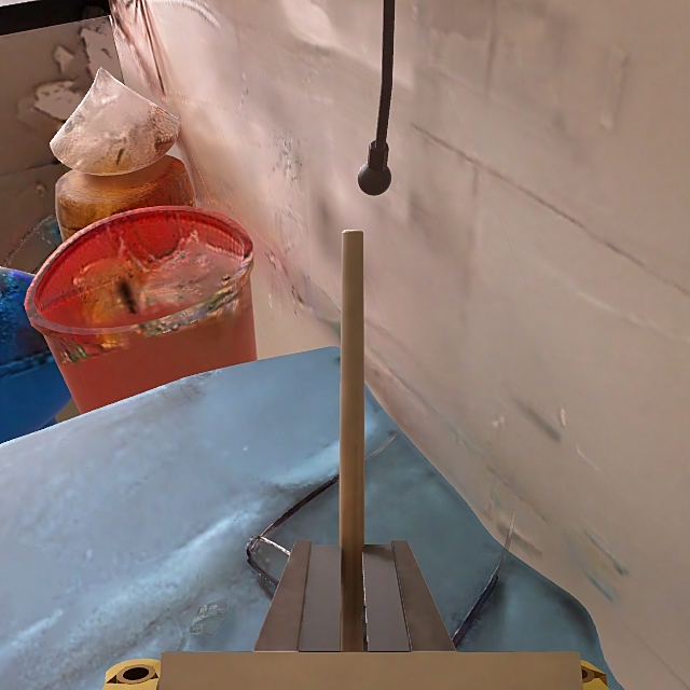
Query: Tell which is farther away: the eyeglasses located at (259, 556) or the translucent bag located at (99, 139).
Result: the translucent bag
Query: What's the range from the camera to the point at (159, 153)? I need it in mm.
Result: 1138 mm
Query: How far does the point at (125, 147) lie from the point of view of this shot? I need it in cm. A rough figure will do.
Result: 110 cm
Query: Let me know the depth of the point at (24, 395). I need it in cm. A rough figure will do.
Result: 97 cm
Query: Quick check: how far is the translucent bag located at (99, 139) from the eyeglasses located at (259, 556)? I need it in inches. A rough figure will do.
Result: 32 in
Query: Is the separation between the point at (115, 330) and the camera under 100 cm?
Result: yes
